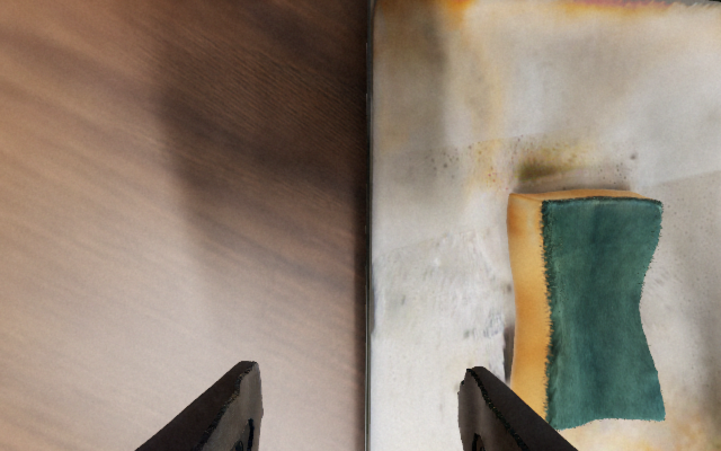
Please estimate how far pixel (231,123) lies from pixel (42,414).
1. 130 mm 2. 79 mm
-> 1
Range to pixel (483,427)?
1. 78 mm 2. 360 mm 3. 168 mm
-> 1
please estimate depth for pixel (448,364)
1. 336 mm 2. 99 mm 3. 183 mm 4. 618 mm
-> 3
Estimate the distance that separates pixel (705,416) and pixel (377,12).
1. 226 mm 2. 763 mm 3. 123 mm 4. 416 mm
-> 1
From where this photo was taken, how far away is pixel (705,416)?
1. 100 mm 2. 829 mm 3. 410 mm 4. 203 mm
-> 4
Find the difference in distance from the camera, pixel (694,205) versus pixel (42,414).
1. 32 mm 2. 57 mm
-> 1
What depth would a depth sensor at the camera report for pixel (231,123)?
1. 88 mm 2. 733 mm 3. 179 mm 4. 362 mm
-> 3
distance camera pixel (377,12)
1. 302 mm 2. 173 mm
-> 2
